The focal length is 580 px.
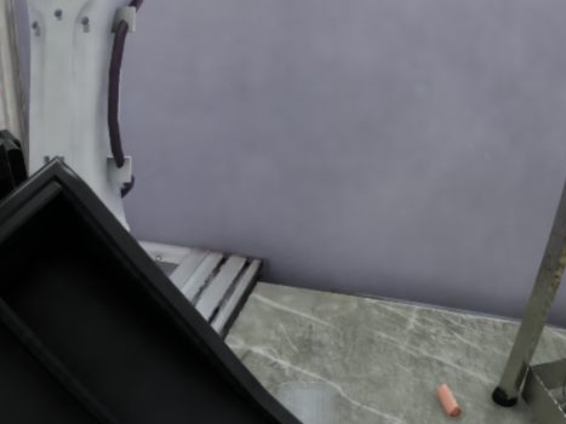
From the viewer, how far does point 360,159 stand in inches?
24.56

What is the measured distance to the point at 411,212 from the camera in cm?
63.2

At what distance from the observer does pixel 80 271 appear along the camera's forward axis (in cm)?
10.4

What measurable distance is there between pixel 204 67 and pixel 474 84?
284 mm

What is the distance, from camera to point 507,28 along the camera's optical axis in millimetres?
530

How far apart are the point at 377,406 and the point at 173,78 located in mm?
408

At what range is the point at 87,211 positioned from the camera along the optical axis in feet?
0.298

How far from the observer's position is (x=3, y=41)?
63.7 centimetres

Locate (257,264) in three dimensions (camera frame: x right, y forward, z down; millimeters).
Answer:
(-30, 692, 63)

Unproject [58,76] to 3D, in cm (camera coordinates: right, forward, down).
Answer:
(-13.2, 32.7, -8.4)

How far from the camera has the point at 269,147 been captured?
2.115ft

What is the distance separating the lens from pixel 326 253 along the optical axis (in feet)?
2.231

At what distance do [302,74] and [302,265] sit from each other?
0.749ft

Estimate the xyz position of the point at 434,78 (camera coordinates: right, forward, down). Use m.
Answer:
(0.152, 0.569, -0.137)

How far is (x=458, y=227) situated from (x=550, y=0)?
26.2 cm

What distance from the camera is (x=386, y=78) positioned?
582 mm
